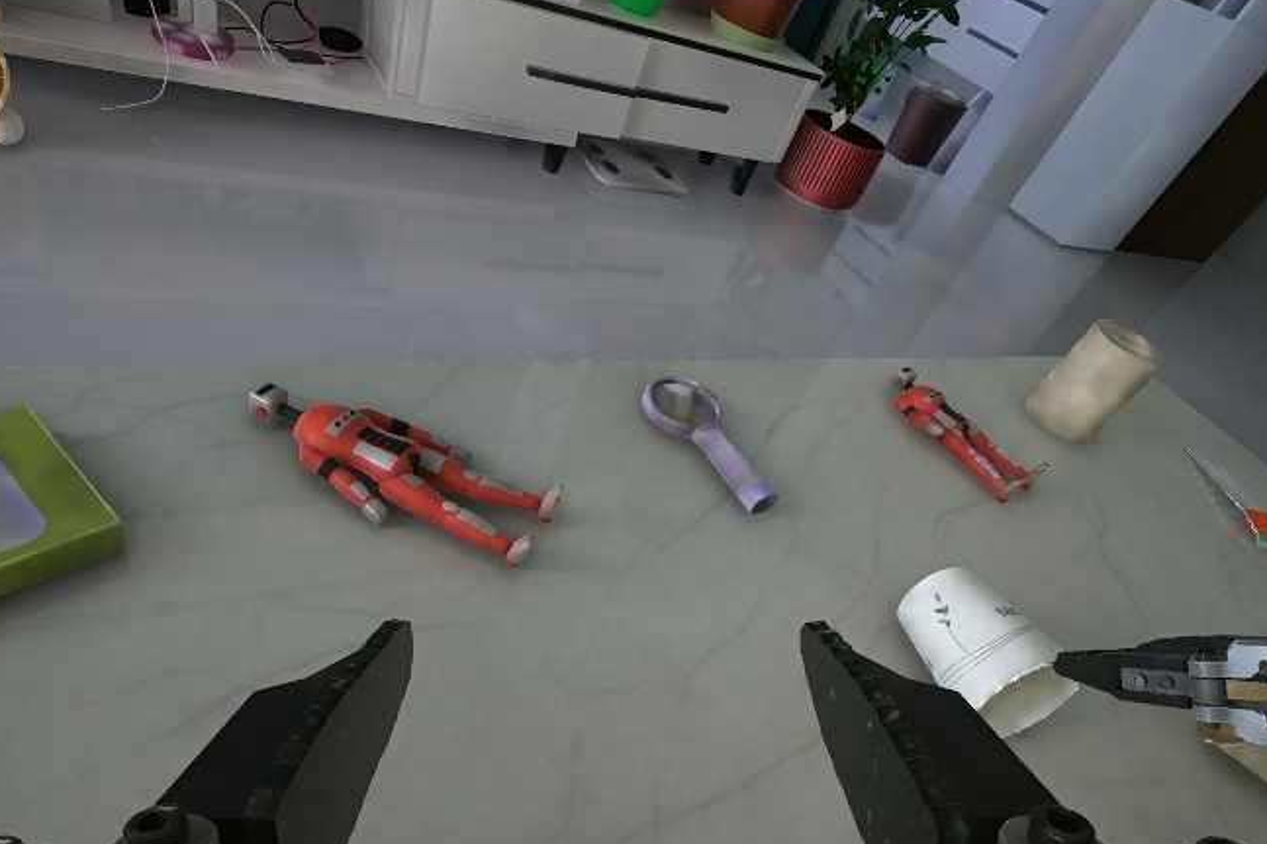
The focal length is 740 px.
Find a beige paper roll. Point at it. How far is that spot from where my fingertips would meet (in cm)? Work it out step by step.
Where the fingertips would meet: at (604, 636), depth ~ 14.1 cm
Beige paper roll: at (1087, 404), depth ~ 73.0 cm
Forward = object depth - fingertip depth = 73.0 - 14.1 = 58.9 cm
Right of the fingertips ~ 48.2 cm
Down from the fingertips ~ -12.7 cm
Distance = sqrt(forward**2 + right**2 + down**2) = sqrt(58.9**2 + 48.2**2 + (-12.7)**2) = 77.2 cm
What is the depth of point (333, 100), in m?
1.628
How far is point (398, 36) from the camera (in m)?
1.589
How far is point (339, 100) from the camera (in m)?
1.633
